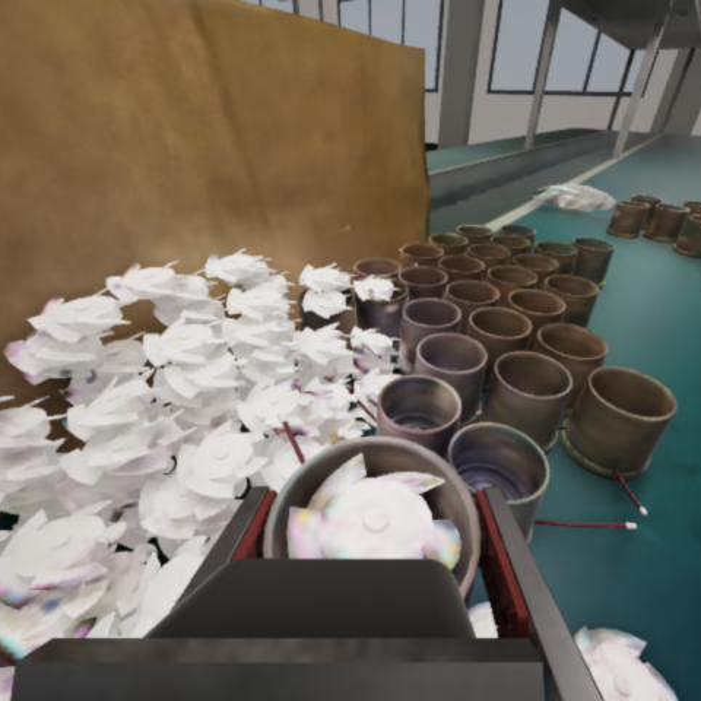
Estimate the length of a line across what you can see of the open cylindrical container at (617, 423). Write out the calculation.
True size ≈ 8.5 cm
Opposite edges: (602, 477), (633, 369)
Apparent size = √((633 − 602)² + (477 − 369)²) = 112 px
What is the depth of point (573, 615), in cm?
19.9
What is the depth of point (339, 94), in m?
0.384
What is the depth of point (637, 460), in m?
0.260
